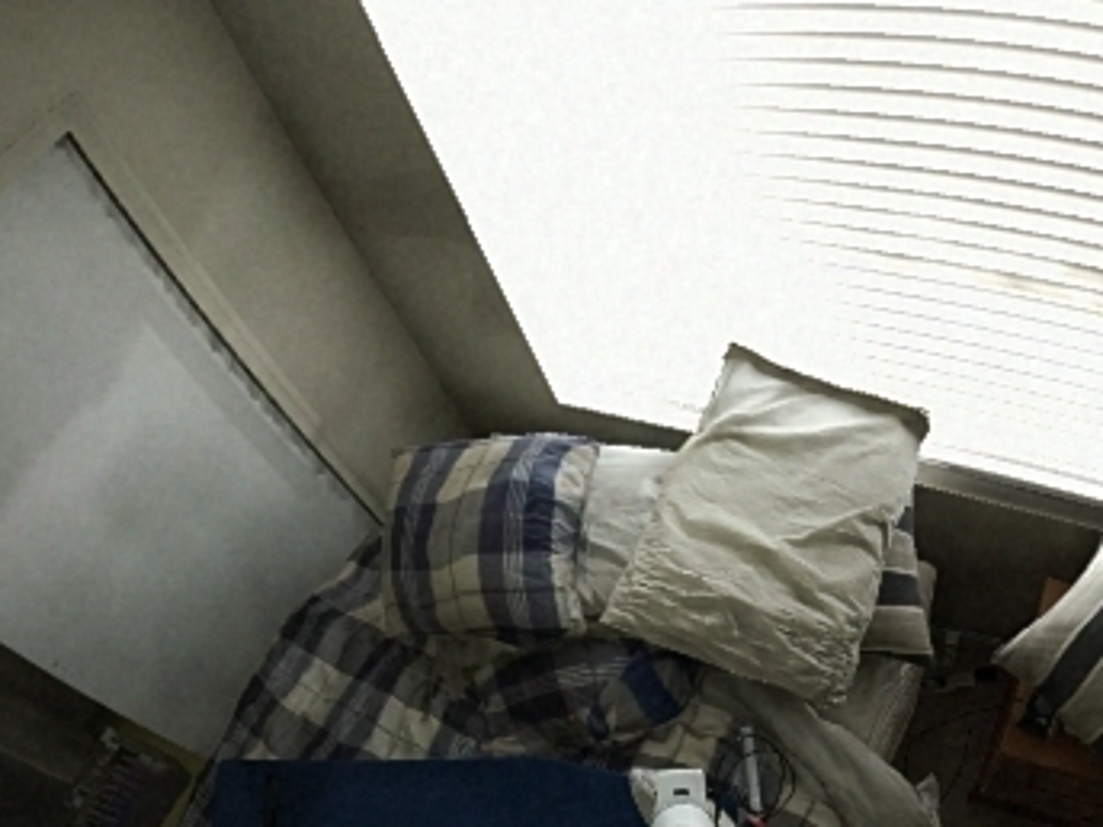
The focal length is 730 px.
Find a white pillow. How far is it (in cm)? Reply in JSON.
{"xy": [796, 476], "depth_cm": 136.3}
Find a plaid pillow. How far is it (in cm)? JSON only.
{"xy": [469, 552], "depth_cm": 146.4}
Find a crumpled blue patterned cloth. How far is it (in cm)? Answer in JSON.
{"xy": [636, 697], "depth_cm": 143.2}
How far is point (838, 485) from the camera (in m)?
1.33
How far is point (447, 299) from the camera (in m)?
1.88
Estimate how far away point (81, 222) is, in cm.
125.9
